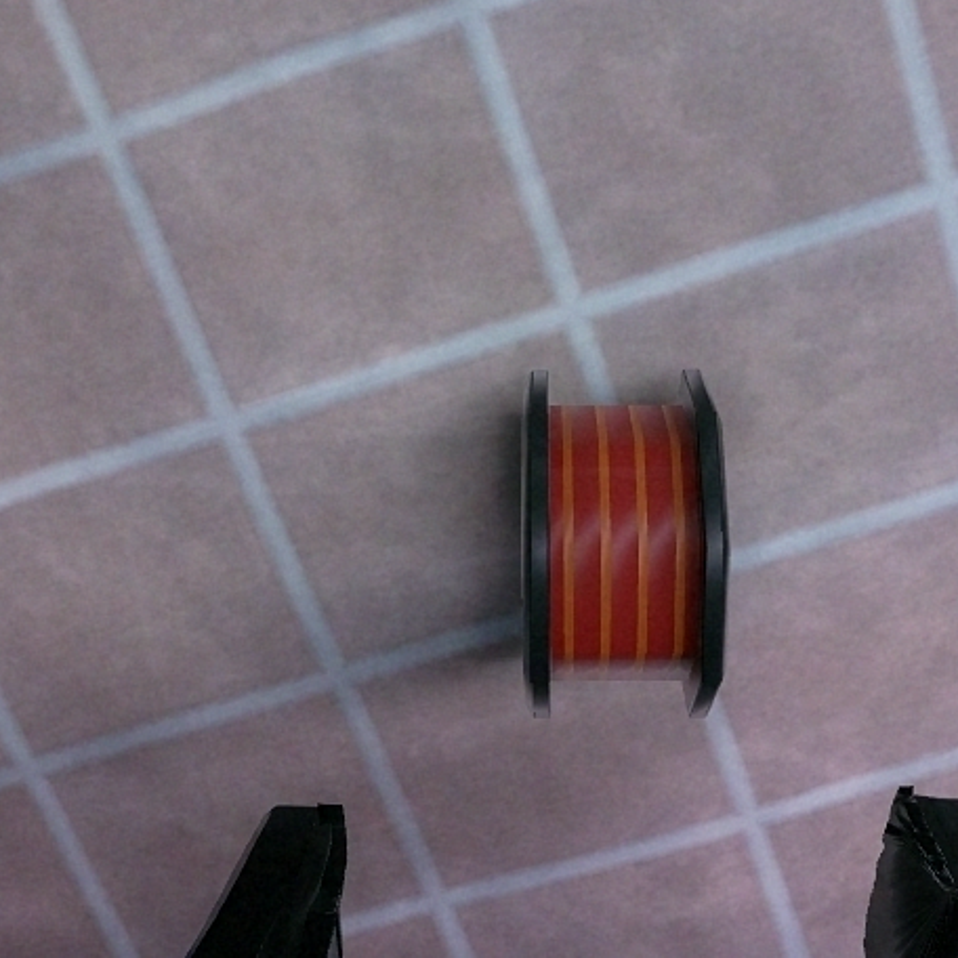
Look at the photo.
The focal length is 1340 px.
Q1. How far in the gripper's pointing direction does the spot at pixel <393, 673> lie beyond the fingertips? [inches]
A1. The spot at pixel <393, 673>: 2.2 inches.

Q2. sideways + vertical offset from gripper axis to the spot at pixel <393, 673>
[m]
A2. Move the gripper 0.027 metres left and 0.029 metres down.

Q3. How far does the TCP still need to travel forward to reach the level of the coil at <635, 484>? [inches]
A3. Close to 1.4 inches.

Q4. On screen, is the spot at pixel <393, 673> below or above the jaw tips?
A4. The spot at pixel <393, 673> appears above the jaw tips in the 2D image.

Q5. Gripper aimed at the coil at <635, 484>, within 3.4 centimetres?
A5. Yep.

